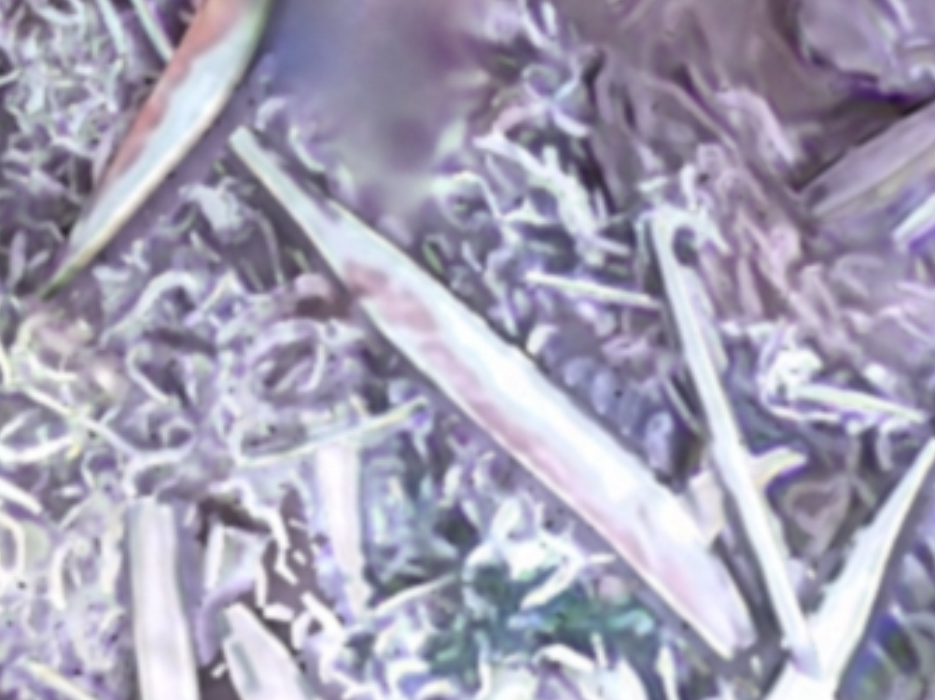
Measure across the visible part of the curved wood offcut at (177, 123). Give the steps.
True size ≈ 2.4 cm
Endpoints: (143, 103), (200, 137)
Size in pixels = √((200 − 143)² + (137 − 103)²) = 66 px
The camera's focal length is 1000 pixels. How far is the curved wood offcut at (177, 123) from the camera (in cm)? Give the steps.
Distance from the camera = focal length × true size / size in pixels = 1000 × 2.4 / 66 = 36.4 cm
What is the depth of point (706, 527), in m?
0.38
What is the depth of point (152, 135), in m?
0.38
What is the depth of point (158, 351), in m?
0.38
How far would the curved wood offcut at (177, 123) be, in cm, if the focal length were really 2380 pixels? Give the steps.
Distance from the camera = focal length × true size / size in pixels = 2380 × 2.4 / 66 = 86.5 cm
